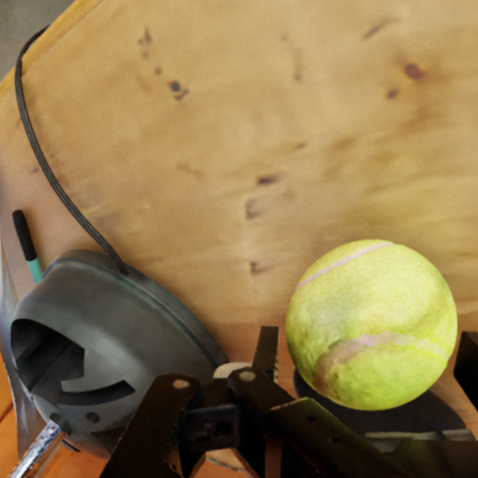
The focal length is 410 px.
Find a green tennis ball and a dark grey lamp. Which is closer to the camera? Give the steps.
Green tennis ball: at (372, 294), depth: about 11.9 cm
Dark grey lamp: at (135, 338), depth: about 21.1 cm
Comparison: 11.9 < 21.1
Answer: green tennis ball
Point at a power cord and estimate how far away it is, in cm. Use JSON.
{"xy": [60, 192], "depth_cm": 19.7}
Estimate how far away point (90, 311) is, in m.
0.208
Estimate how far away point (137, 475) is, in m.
0.072
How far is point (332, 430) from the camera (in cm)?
8.3
